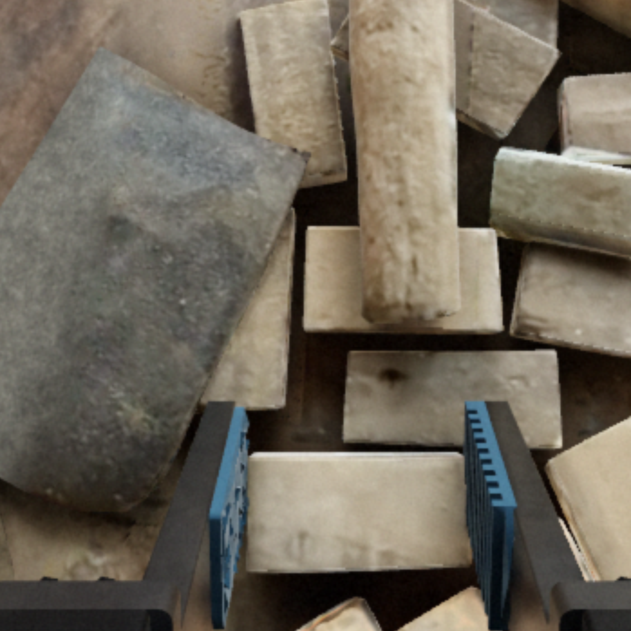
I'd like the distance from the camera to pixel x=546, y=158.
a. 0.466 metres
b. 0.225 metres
b
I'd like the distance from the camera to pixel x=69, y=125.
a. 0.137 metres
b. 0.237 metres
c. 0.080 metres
b
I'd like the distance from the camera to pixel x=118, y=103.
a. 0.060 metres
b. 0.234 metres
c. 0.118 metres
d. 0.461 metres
b
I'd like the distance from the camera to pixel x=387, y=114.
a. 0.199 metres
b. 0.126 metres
a
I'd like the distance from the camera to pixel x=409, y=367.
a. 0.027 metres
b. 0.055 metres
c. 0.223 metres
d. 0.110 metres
c
